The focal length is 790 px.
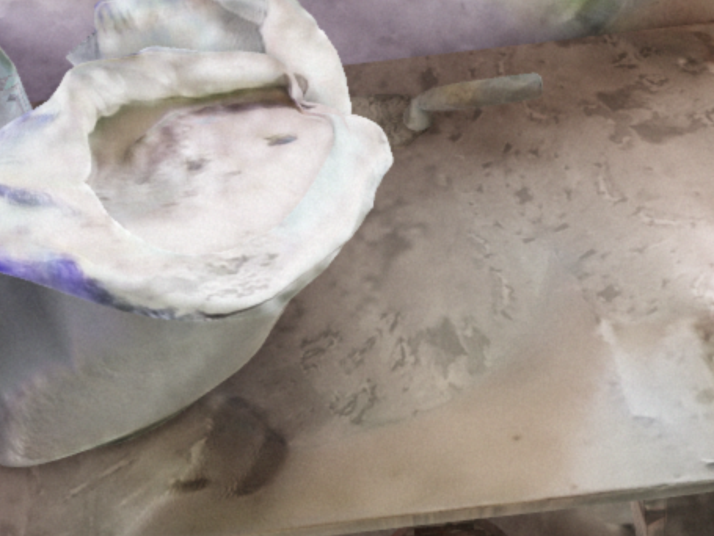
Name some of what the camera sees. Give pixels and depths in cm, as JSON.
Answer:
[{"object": "open sack", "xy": [173, 286], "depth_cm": 56.3}]

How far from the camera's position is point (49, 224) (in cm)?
59.3

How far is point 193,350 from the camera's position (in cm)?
65.3

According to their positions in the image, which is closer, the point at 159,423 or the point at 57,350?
the point at 57,350

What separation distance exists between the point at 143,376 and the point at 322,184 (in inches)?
8.55

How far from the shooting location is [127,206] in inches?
26.81

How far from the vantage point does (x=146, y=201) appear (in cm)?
68.4

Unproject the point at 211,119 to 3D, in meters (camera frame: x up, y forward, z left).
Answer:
(0.136, 0.725, 0.134)

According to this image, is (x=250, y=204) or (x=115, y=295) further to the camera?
(x=250, y=204)

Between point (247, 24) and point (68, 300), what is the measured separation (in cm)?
31.5

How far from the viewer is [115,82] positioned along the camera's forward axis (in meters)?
0.693

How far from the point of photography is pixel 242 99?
74.9 centimetres

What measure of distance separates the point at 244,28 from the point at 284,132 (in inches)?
5.75

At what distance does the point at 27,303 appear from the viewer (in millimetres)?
689

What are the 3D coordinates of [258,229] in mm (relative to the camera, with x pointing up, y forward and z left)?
(31, 635, 79)

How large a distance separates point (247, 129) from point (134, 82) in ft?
0.354

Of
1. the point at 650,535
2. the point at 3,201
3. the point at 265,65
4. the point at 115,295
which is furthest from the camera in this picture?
the point at 650,535

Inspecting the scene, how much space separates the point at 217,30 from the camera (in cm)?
78.3
